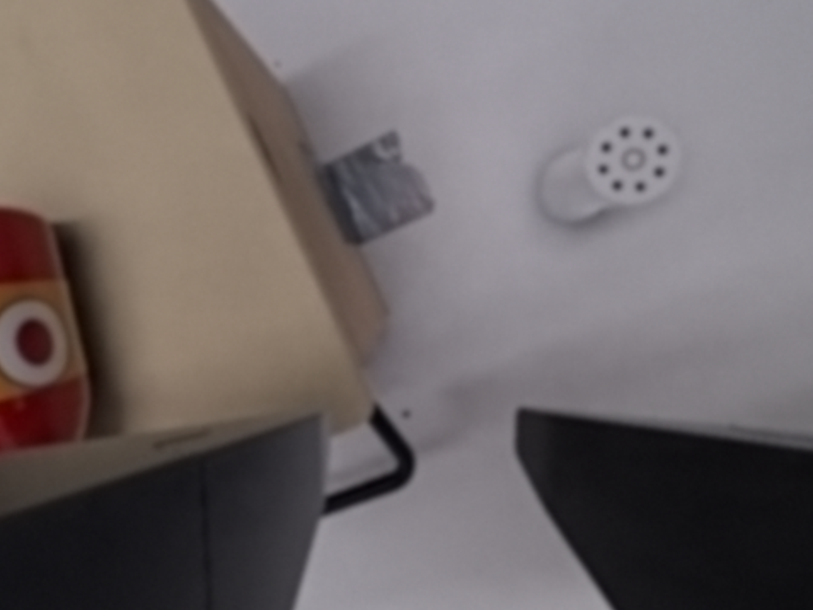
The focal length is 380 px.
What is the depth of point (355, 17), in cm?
19.0
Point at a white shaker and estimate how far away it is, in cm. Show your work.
Pixel: (580, 178)
Edges: (542, 205), (678, 137)
Size in pixels = √((678 − 542)² + (205 − 137)²) = 152 px
True size ≈ 5.7 cm
Distance = focal length × true size ÷ size in pixels = 380 × 5.7 ÷ 152 = 14.2 cm
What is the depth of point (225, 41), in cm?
12.2
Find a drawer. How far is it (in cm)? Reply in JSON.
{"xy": [357, 496], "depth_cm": 15.6}
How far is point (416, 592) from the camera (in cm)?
20.9
